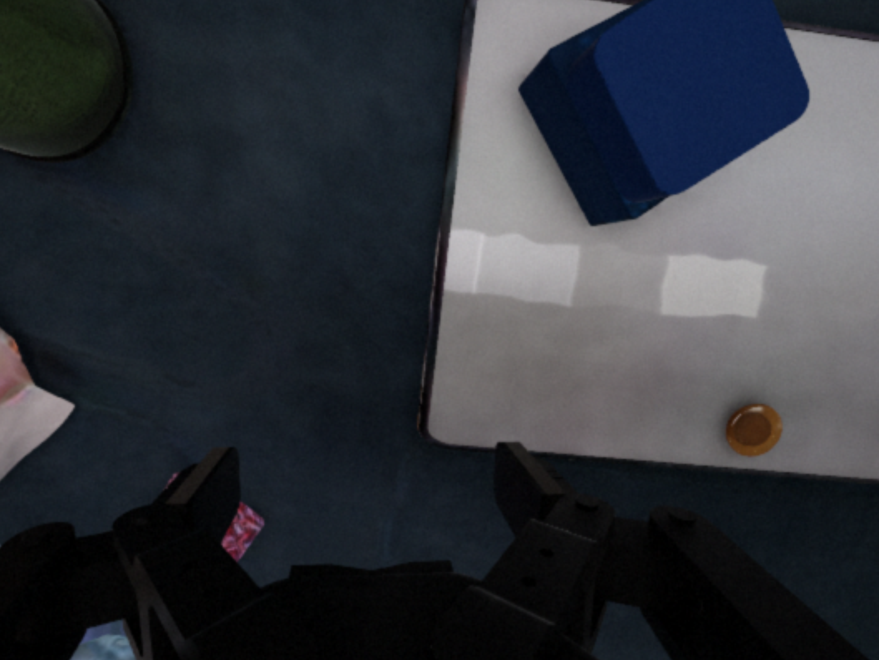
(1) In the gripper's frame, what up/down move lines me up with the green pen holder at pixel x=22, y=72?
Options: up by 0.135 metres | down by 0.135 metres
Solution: up by 0.135 metres
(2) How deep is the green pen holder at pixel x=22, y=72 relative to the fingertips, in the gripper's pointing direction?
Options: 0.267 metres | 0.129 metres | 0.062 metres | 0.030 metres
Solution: 0.030 metres
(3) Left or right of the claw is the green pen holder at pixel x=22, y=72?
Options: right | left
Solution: left
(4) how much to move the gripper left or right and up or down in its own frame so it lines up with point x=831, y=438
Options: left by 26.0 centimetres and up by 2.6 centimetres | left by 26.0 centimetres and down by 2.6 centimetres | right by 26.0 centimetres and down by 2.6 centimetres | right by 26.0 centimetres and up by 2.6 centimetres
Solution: right by 26.0 centimetres and down by 2.6 centimetres
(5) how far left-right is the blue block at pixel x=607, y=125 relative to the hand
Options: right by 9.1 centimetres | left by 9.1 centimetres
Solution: right by 9.1 centimetres
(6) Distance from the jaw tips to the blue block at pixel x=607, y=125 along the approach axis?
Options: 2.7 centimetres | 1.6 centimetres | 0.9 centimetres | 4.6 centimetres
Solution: 2.7 centimetres
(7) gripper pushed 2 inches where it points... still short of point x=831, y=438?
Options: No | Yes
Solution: Yes
